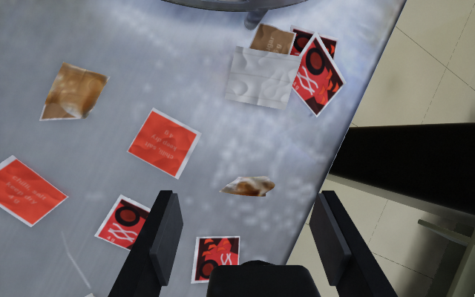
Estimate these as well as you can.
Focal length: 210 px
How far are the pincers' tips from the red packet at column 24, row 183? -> Around 19.8 centimetres.
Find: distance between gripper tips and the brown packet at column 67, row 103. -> Around 18.1 centimetres.
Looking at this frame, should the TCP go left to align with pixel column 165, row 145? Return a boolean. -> True
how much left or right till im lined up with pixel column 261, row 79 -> Right 1.9 centimetres.
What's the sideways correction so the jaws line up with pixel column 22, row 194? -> Left 19.0 centimetres.
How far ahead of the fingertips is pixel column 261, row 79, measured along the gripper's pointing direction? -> Around 13.3 centimetres.
